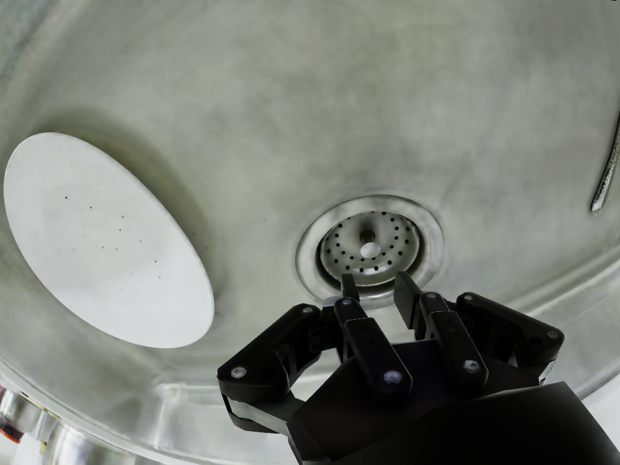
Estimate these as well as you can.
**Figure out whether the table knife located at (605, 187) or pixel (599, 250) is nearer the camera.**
the table knife located at (605, 187)

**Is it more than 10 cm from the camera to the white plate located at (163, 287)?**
yes

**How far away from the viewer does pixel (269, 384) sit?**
7.1 cm

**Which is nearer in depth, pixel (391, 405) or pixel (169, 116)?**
pixel (391, 405)

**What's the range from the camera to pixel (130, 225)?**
16.2 cm

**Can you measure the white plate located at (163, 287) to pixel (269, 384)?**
16.9 cm

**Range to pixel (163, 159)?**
14.3 cm

